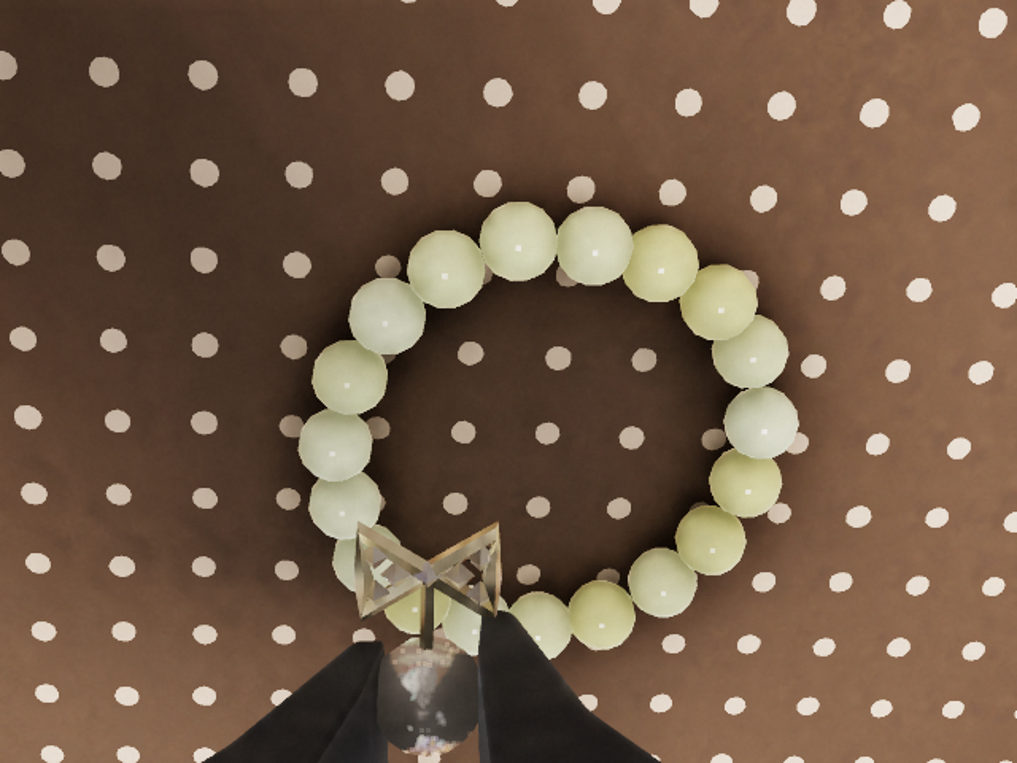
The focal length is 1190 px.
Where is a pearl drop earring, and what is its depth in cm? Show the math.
Pixel: (417, 719)
Opposite edges: (427, 561), (427, 756)
Apparent size = 756 - 561 = 195 px
Actual size ≈ 1.8 cm
Depth = focal length × actual size / apparent size = 1190 × 1.8 / 195 = 11.0 cm
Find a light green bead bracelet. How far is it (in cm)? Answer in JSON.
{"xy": [378, 307], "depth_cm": 15.3}
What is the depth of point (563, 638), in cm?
17.7
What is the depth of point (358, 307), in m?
0.154
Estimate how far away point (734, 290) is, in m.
0.155
